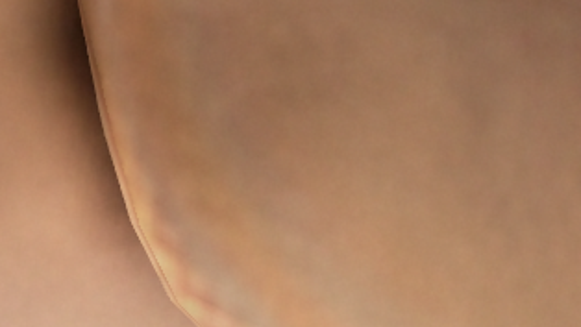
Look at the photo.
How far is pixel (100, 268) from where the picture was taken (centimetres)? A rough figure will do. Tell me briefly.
The z-distance from the camera to pixel (100, 268) is 10 centimetres.
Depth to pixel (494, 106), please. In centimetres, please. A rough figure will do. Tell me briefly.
Pixel (494, 106) sits 8 centimetres from the camera.
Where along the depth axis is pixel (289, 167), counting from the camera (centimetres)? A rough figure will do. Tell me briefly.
The depth of pixel (289, 167) is 9 centimetres.
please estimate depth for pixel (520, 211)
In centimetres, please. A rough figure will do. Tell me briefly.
Pixel (520, 211) lies at roughly 9 centimetres from the camera.
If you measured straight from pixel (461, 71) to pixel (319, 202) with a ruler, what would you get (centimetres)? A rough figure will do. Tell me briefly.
From pixel (461, 71) to pixel (319, 202) it is 1 centimetre.
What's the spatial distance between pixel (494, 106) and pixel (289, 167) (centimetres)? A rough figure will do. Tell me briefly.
The distance of pixel (494, 106) from pixel (289, 167) is about 1 centimetre.
